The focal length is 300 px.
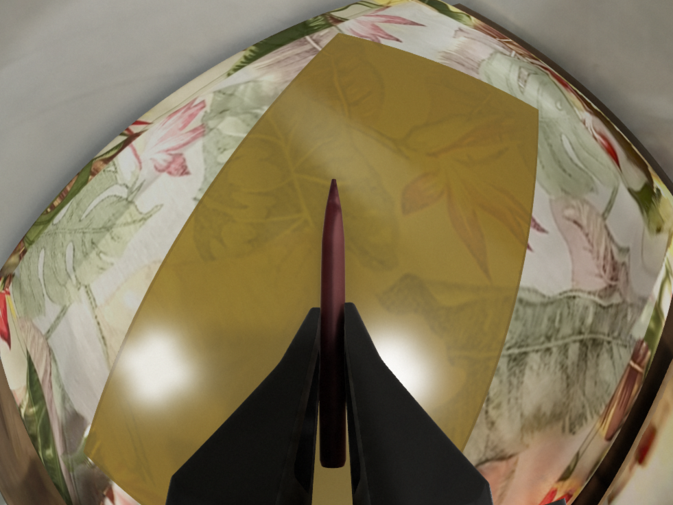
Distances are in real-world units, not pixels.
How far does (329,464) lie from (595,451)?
0.140 metres

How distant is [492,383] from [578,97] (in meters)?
0.232

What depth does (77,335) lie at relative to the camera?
0.374 ft

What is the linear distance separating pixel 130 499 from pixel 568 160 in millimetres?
308

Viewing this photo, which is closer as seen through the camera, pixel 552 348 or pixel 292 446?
pixel 292 446

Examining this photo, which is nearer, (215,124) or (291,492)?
(291,492)

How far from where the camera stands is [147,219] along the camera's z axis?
0.439 ft

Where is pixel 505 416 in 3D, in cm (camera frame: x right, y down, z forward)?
(7.2, 7.0, 10.3)

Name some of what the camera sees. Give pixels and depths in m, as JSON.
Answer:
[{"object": "dark red pen", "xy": [330, 305], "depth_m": 0.107}]

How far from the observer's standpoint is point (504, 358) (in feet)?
0.366

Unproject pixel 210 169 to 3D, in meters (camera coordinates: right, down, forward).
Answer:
(-0.065, -0.042, 0.142)

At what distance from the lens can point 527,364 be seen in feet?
0.361

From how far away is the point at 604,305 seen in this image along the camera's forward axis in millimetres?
117

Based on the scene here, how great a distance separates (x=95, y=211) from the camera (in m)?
0.137

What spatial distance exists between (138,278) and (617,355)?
0.820 ft

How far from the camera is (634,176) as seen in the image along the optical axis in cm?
14.5

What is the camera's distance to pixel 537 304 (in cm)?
11.9

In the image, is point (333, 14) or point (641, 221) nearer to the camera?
point (641, 221)
